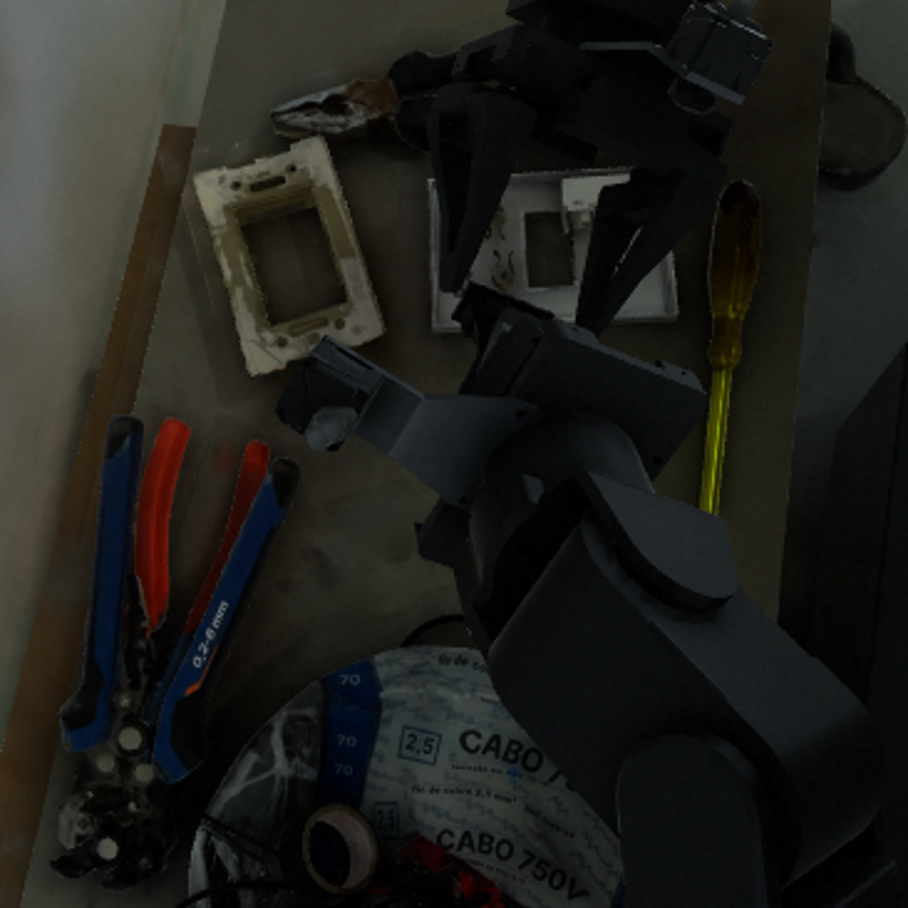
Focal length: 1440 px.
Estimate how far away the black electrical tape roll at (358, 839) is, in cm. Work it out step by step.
Actual span ≈ 4.4 cm
Edge pixels: (283, 871), (376, 836)
Span in pixels = √((376 − 283)² + (871 − 836)²) = 99 px
Distance = focal length × actual span / span in pixels = 1440 × 4.4 / 99 = 64.0 cm
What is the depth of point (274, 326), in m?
0.720
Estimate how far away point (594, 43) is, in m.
0.547
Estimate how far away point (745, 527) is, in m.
0.689
